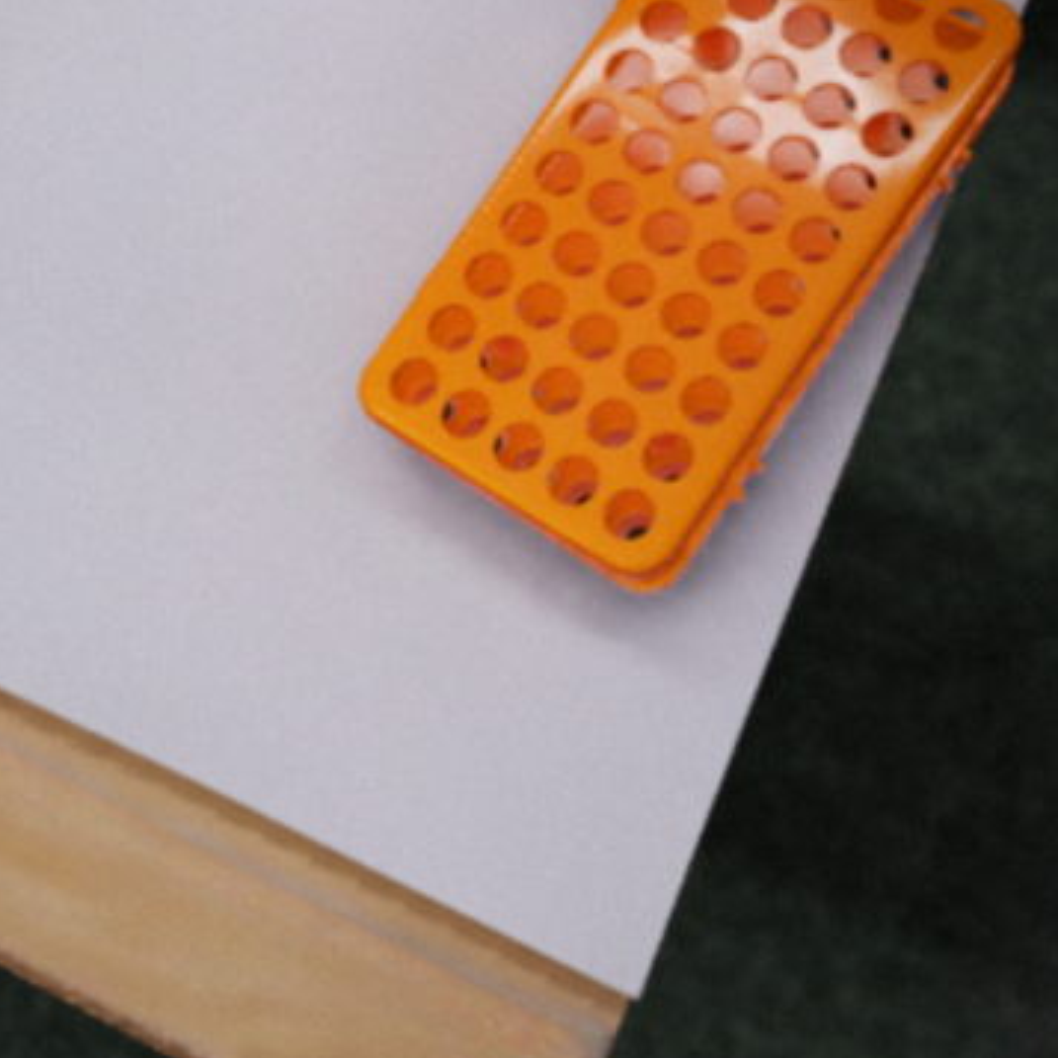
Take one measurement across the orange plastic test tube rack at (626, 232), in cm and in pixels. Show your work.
True span ≈ 13.0 cm
Opposite edges: (542, 114), (850, 321)
Apparent span = √((850 − 542)² + (321 − 114)²) = 371 px
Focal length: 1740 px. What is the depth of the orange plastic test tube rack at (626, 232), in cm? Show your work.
Distance = focal length × true span / apparent span = 1740 × 13.0 / 371 = 61.0 cm
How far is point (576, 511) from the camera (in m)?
0.584
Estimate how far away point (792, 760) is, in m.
1.146
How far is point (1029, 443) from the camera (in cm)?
115.7
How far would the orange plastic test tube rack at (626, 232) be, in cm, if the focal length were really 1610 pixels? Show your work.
Distance = focal length × true span / apparent span = 1610 × 13.0 / 371 = 56.4 cm
